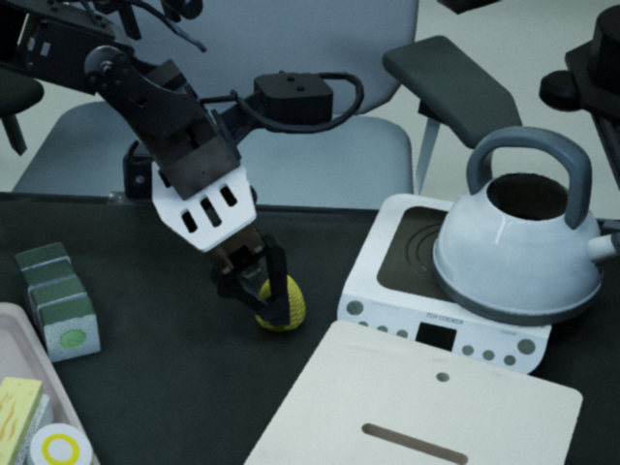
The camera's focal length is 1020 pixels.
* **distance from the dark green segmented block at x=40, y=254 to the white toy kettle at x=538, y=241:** 36.9 cm
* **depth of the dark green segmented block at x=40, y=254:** 77.2 cm
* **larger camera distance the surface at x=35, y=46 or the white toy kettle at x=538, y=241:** the white toy kettle at x=538, y=241
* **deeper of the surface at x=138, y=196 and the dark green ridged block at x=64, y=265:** the surface at x=138, y=196
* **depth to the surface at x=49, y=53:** 60.4 cm
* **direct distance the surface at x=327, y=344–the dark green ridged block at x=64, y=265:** 26.1 cm
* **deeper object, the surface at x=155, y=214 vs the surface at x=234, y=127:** the surface at x=155, y=214
